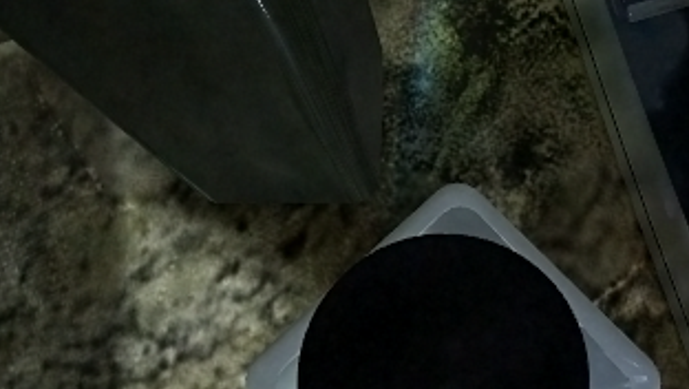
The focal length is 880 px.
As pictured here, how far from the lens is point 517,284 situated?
0.164 m

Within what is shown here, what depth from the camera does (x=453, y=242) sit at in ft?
0.553

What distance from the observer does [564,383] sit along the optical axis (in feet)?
0.519

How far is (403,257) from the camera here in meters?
0.169

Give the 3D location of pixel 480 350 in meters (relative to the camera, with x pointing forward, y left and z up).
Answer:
(0.162, -0.025, -0.030)

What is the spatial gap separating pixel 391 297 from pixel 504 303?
21 mm

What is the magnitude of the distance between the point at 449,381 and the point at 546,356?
0.019 m

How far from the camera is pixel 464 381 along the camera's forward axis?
0.529ft

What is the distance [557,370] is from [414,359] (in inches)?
1.06

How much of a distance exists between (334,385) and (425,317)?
2.1cm

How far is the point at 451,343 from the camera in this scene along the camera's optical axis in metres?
0.164

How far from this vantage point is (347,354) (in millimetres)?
166

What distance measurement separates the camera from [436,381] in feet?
0.532

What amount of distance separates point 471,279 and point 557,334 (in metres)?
0.019

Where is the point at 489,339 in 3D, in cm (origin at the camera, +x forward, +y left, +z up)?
(16.3, -2.7, -2.8)

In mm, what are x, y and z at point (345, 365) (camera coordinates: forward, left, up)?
(166, -1, -32)

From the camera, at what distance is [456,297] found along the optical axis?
0.166m
